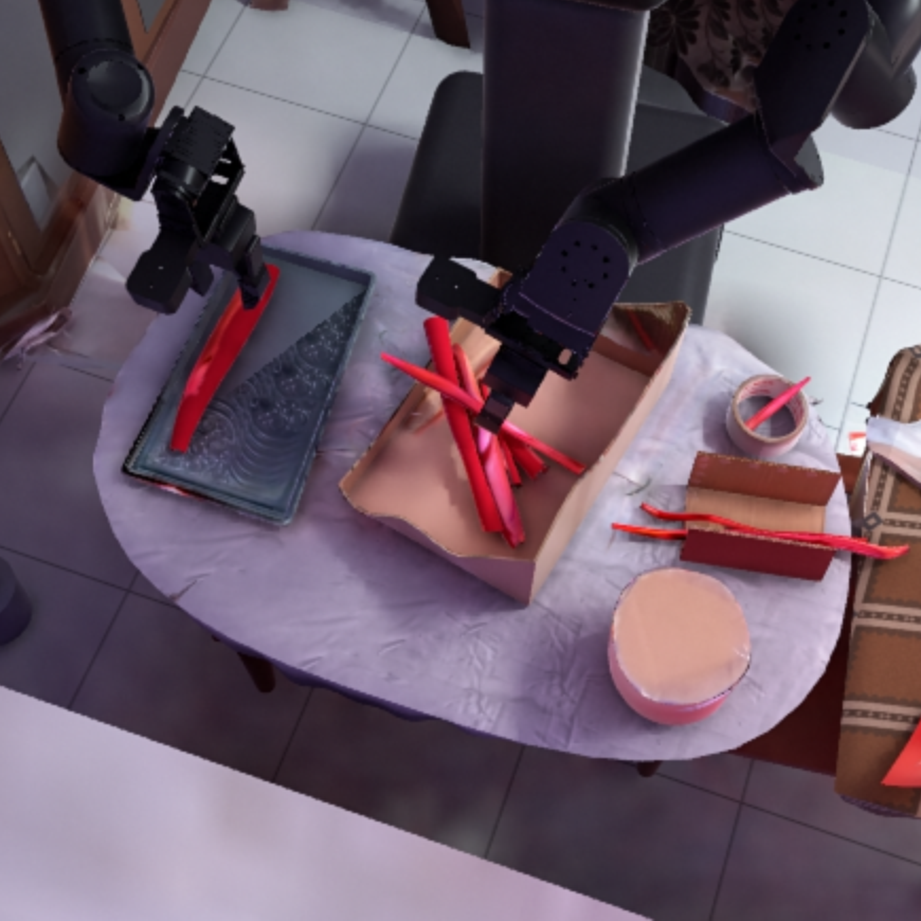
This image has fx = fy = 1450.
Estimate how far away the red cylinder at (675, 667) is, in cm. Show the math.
Real size ≈ 15.5 cm
Edges: (664, 724), (695, 571)
Size in the image = √((695 - 664)² + (724 - 571)²) = 156 px
Depth = focal length · real size / size in the image = 1450 · 15.5 / 156 = 144.1 cm
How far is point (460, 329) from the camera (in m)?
1.655
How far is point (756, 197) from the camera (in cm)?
120.7
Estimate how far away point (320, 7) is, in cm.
262.1
